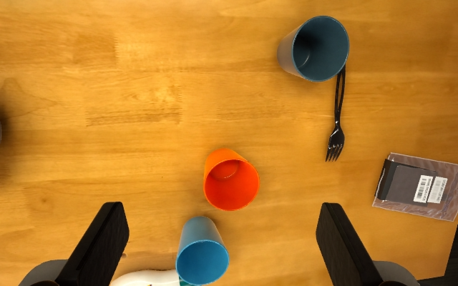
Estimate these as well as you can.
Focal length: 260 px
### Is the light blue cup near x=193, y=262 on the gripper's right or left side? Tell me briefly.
Should be left.

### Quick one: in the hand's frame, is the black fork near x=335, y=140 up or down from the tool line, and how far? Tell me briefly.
You'd move 4.4 inches down.

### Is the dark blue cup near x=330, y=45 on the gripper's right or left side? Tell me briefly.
Should be right.

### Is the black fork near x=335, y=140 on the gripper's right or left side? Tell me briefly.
Should be right.

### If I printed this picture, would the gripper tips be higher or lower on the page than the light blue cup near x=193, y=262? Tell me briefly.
In the picture, the gripper tips appear higher than the light blue cup near x=193, y=262.

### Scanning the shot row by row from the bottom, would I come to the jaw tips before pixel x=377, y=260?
No.

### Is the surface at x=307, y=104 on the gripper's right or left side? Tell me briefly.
Should be right.

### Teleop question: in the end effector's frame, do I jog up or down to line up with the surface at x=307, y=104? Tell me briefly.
Move the gripper down.

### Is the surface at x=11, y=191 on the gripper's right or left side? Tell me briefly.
Should be left.

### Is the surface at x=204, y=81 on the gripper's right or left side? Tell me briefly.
Should be left.

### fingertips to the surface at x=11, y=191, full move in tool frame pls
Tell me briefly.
You'd move 12.3 inches left, 6.0 inches down and 8.1 inches forward.

